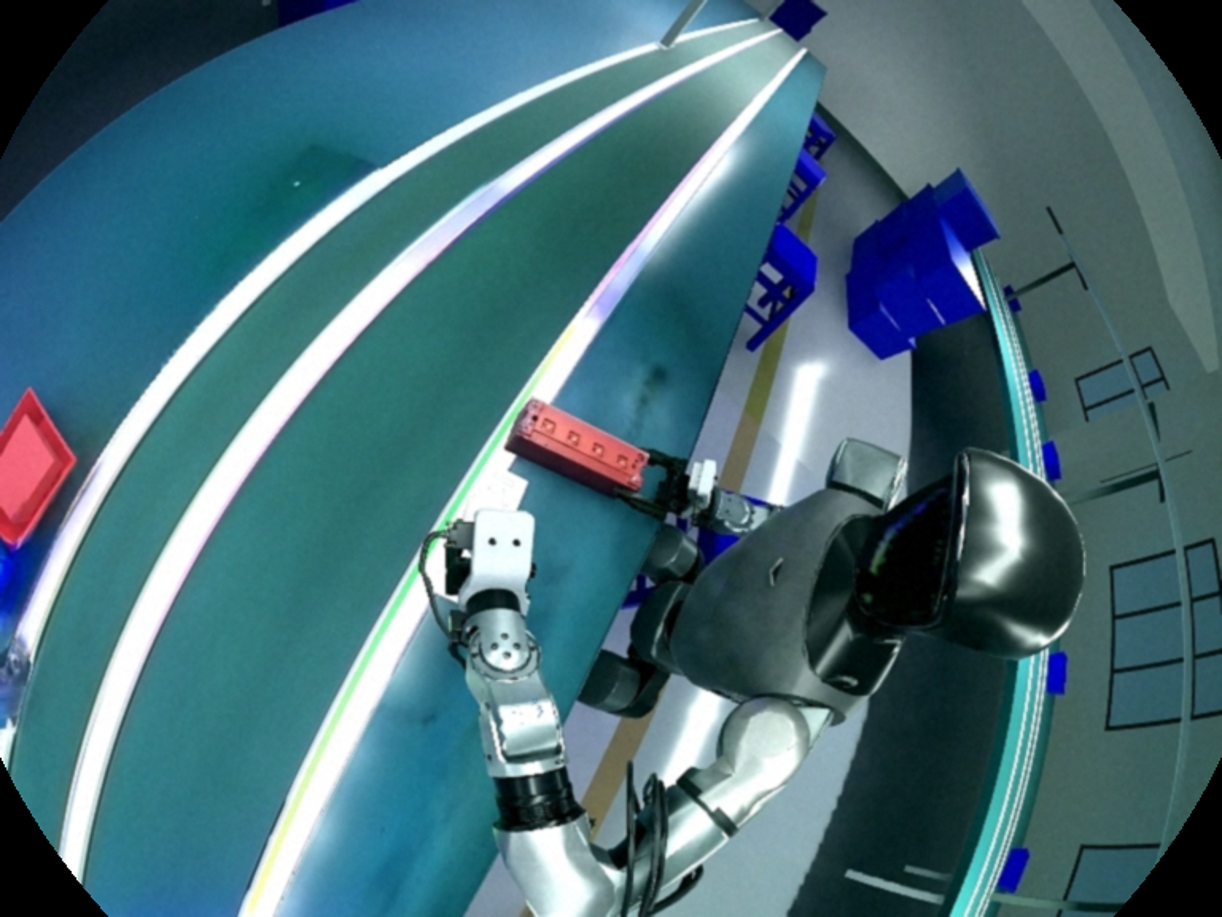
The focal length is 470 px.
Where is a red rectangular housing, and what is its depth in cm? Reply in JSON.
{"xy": [556, 440], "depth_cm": 57.4}
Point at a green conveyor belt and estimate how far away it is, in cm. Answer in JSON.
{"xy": [430, 416], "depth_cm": 57.5}
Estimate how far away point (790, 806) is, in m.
1.501
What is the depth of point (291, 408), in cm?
48.9
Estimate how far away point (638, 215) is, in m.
0.872
